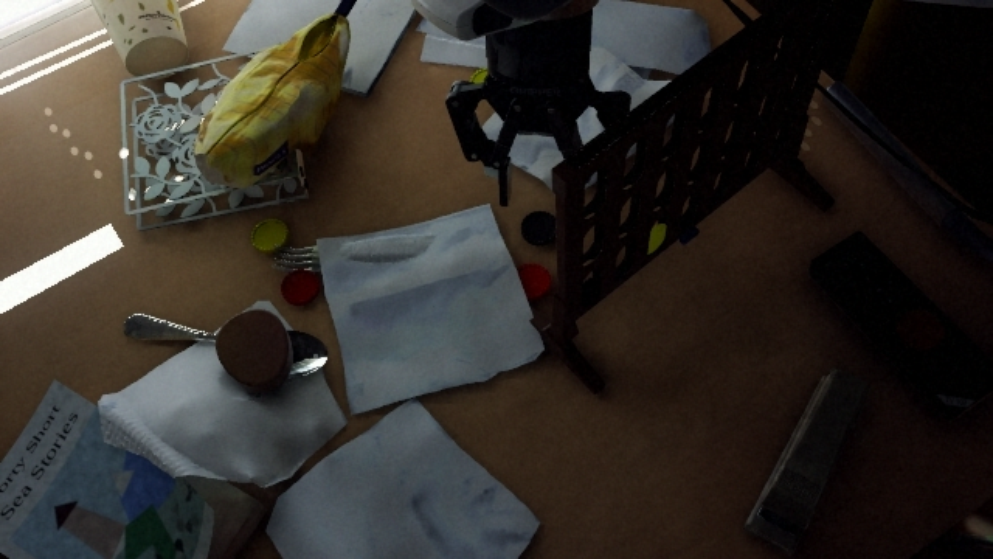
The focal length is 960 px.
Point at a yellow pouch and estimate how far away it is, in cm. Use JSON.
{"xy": [278, 124], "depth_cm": 79.8}
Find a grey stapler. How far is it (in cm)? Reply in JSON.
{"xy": [832, 399], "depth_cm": 70.0}
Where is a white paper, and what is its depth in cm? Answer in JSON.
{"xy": [444, 275], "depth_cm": 80.1}
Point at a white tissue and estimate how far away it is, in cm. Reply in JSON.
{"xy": [252, 437], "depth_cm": 72.6}
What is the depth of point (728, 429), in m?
0.74
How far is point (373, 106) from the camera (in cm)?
91.7
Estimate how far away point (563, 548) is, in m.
0.70
